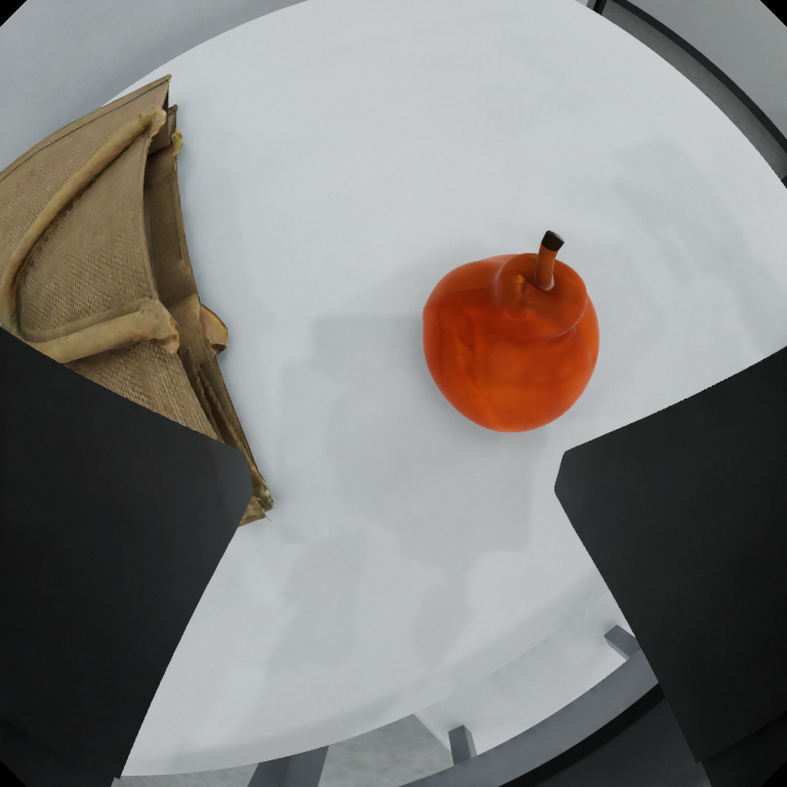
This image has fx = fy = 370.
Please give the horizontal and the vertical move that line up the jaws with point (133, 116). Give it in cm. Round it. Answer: 21 left, then 18 up
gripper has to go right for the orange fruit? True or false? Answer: True.
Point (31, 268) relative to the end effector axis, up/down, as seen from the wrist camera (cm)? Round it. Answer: 6 up
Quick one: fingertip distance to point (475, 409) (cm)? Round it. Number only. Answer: 8
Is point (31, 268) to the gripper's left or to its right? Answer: left
